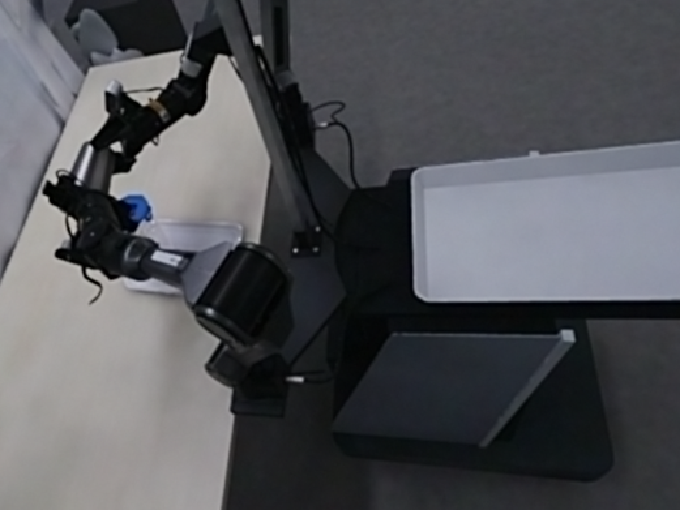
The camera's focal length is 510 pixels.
Input: depth from camera for pixel 313,191
Report lengths in m. Answer in JSON.
Output: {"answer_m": 1.12}
Input: Which one's nearer, pixel 180,231 or pixel 473,436? Answer in JSON.
Output: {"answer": "pixel 180,231"}
Input: Pixel 364,345 is it farther from camera than pixel 474,442? Answer in JSON.
Output: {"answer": false}
Input: Depth reading at pixel 430,273? Report lengths in m. Answer in JSON.
Output: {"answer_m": 0.99}
Input: What's the depth of pixel 469,435 in this frame? Report lengths in m. Answer in JSON.
Output: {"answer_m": 1.38}
Input: Estimate the distance that separates pixel 469,435 and pixel 474,442. Report lengths in m. Answer in JSON.
Output: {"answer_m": 0.07}
